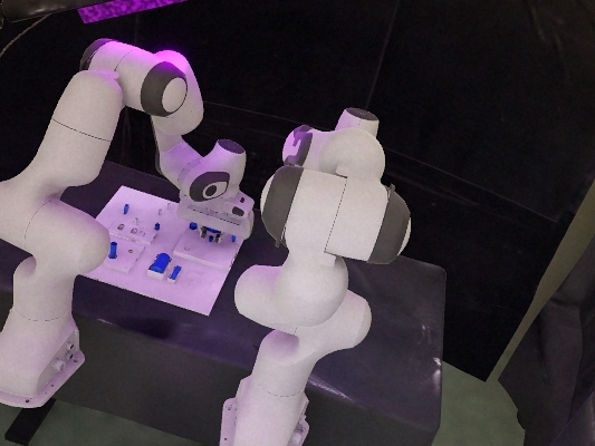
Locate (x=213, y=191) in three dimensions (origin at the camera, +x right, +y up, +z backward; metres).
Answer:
(-0.199, 0.076, -1.665)

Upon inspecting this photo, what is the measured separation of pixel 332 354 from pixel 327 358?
0.020m

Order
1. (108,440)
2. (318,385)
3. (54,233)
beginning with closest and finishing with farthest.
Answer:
(54,233), (318,385), (108,440)

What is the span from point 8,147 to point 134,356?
3.252 ft

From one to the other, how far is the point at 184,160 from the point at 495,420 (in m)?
1.670

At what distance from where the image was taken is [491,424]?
8.580ft

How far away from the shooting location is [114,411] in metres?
1.742

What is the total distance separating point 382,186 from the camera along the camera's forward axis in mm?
1013

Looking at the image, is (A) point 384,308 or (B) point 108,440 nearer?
(A) point 384,308

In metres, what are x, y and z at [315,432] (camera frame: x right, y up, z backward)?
(0.042, -0.491, -1.638)

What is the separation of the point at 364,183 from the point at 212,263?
882mm

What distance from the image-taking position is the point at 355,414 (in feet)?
5.206

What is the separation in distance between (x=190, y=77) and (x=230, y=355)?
63.0 centimetres

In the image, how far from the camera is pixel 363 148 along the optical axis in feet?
3.358

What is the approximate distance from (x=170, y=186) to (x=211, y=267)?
0.363 meters

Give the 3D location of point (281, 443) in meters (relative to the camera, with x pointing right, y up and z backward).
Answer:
(-0.030, -0.429, -1.360)

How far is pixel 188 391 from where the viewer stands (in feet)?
5.433

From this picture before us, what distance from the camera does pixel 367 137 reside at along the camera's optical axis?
3.399ft

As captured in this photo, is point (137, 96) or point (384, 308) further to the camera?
point (384, 308)

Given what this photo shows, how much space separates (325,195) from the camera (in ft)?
3.164

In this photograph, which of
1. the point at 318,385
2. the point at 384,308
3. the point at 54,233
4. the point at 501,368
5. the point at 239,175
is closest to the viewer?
the point at 54,233

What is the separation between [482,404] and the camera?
268.6 centimetres
